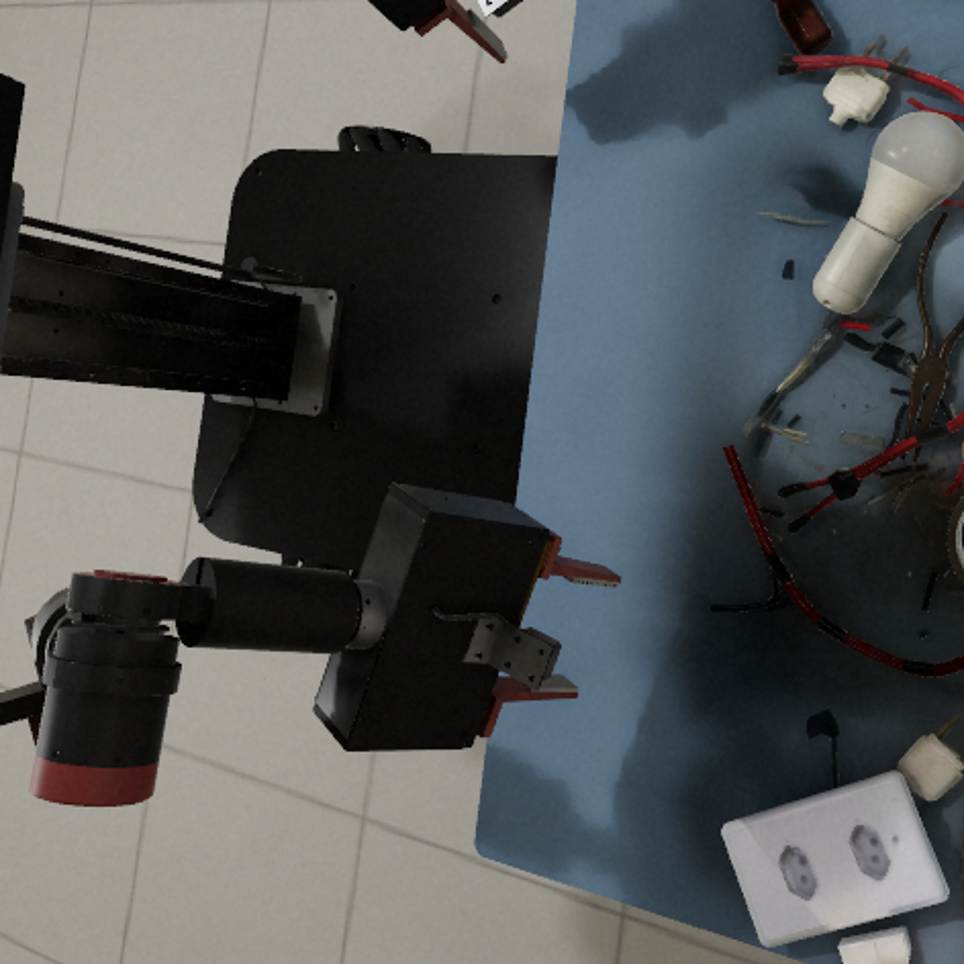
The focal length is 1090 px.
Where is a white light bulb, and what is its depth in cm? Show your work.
Pixel: (903, 178)
Endpoints: (882, 234), (942, 114)
Size in the image = sqrt((942 - 882)^2 + (234 - 114)^2) = 134 px
Actual size: about 8.0 cm
Depth = focal length * actual size / size in the image = 1090 * 8.0 / 134 = 65.1 cm
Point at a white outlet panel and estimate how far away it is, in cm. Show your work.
Pixel: (813, 866)
Endpoints: (741, 891), (926, 833)
Size in the image = sqrt((926 - 741)^2 + (891 - 833)^2) = 194 px
Actual size: about 12.4 cm
Depth = focal length * actual size / size in the image = 1090 * 12.4 / 194 = 69.7 cm
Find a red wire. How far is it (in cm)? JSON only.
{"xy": [891, 660], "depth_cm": 67.3}
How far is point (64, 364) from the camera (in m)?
1.115
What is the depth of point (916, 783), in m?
0.677
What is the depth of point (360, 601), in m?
0.578
